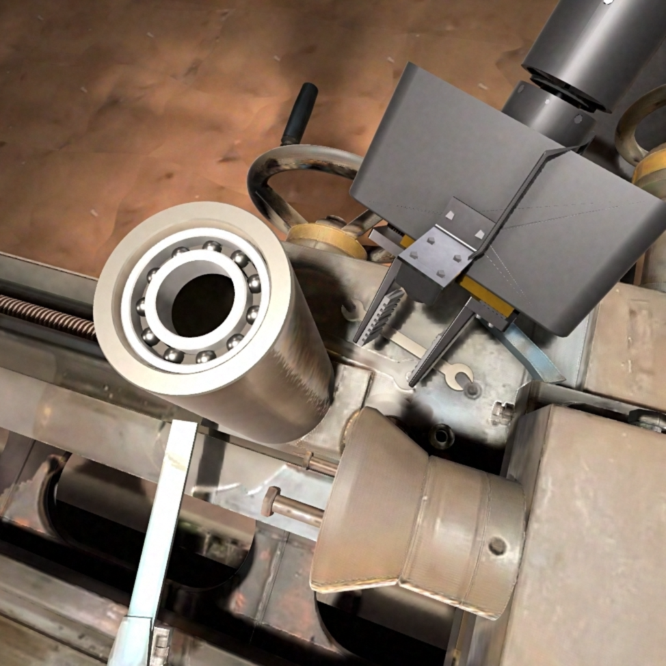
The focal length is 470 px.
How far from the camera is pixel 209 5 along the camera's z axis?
149.7 centimetres

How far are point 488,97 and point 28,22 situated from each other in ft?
4.972

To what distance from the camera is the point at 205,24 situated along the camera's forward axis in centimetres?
147.7

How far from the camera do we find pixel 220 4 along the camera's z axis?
1492 millimetres

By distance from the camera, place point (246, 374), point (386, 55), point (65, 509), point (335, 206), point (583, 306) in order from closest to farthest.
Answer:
point (246, 374) < point (583, 306) < point (65, 509) < point (335, 206) < point (386, 55)

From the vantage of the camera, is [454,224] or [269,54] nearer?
[454,224]

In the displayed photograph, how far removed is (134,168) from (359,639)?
1.303 m

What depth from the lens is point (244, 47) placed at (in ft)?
4.696

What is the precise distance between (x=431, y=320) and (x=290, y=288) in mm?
209

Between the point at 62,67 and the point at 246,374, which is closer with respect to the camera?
the point at 246,374

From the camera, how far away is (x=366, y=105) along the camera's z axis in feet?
4.326

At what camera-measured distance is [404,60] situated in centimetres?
134.4

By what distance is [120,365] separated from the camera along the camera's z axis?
0.668 ft

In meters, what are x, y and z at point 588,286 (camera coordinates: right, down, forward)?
(0.119, -0.022, 0.221)

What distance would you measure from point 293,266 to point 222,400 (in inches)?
8.81

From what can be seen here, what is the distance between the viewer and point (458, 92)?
0.227m

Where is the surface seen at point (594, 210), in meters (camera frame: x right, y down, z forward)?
(0.116, -0.055, 0.211)
